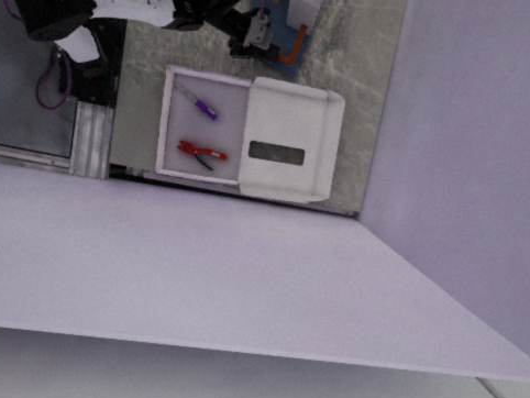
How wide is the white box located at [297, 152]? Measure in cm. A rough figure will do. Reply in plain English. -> The width across the white box located at [297, 152] works out to 28 cm.
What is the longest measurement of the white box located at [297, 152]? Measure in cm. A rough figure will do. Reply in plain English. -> At its longest, the white box located at [297, 152] measures roughly 48 cm.
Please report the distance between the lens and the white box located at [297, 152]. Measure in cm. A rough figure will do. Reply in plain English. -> The camera is separated from the white box located at [297, 152] by 111 cm.
